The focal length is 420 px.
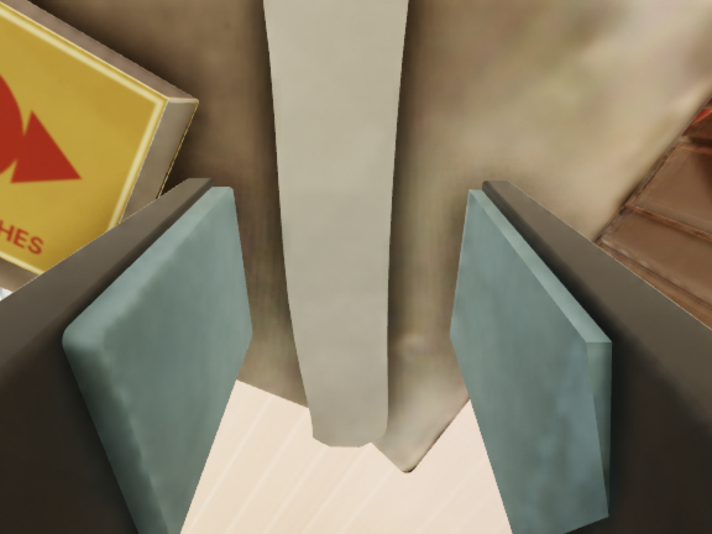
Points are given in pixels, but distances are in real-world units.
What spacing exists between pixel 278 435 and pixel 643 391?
3.947 feet

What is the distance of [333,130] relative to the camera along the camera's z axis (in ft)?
0.207

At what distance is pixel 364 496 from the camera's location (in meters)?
1.203

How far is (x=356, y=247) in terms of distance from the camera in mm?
72

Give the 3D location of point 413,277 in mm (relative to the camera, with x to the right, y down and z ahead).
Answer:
(12, 2, 84)

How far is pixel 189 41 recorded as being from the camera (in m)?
0.069

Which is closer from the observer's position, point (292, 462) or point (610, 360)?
point (610, 360)

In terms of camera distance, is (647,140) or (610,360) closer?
(610,360)

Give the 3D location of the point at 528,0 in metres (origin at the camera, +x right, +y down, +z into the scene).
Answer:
(0.028, -0.043, 0.067)

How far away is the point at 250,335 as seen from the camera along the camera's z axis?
7.6cm

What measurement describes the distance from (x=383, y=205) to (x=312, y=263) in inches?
0.64

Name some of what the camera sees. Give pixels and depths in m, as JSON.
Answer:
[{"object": "light grey spatula", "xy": [340, 277], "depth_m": 0.075}]

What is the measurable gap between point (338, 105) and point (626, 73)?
5.0cm

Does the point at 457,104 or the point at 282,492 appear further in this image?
the point at 282,492

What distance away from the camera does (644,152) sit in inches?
2.96

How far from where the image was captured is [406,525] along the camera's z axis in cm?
124.7

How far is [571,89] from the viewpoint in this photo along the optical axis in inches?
2.82

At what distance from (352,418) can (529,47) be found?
0.256 ft
